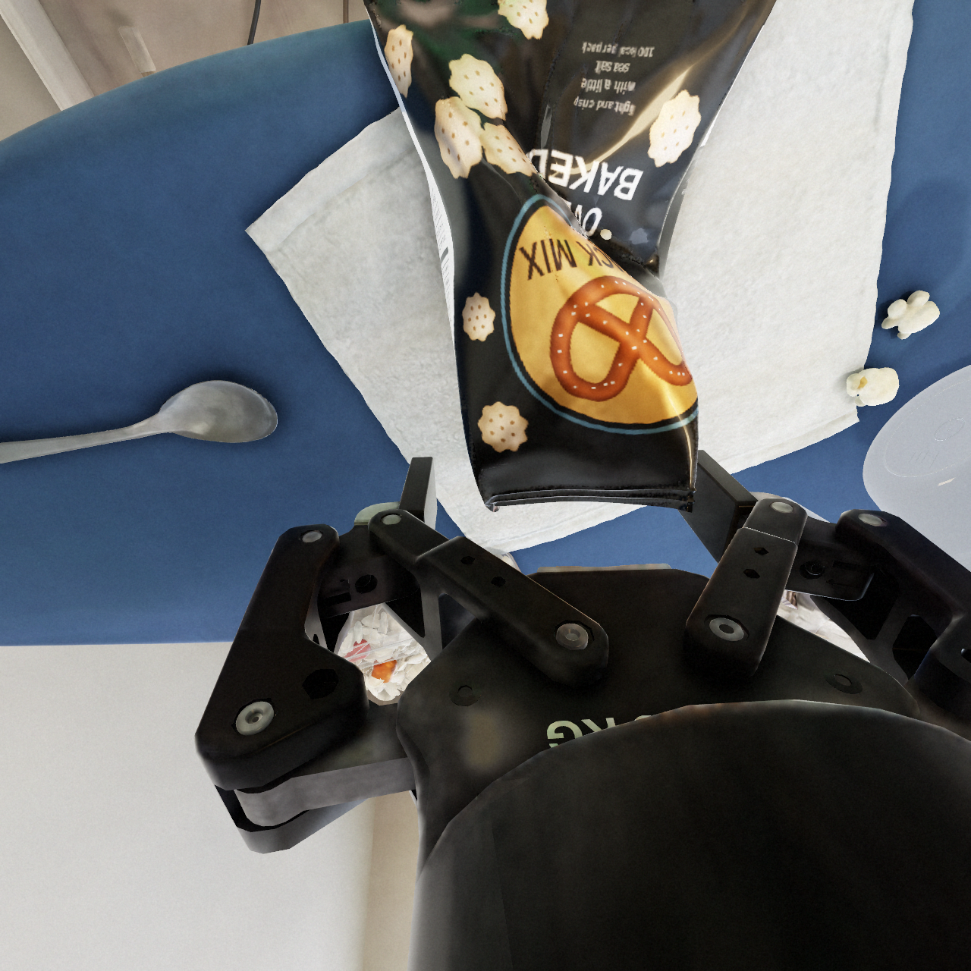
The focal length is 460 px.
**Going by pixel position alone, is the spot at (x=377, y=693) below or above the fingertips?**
In the camera image, the spot at (x=377, y=693) is below the fingertips.

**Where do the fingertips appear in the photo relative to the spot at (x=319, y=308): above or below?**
The fingertips appear below the spot at (x=319, y=308) in the photo.

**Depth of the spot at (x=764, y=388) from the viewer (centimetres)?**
The depth is 24.0 cm.

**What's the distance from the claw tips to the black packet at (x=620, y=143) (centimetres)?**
My estimate: 10.4 cm.

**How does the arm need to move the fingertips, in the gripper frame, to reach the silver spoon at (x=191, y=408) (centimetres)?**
Move the gripper 16.3 cm to the left, 0.3 cm up and 5.9 cm forward.

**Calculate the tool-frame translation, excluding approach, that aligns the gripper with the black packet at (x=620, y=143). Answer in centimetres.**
The sideways and vertical offset from the gripper's axis to the black packet at (x=620, y=143) is 1.8 cm to the right and 10.0 cm up.

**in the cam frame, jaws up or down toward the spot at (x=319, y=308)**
Up.

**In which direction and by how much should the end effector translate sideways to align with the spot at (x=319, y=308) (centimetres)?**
Approximately 9.3 cm to the left.

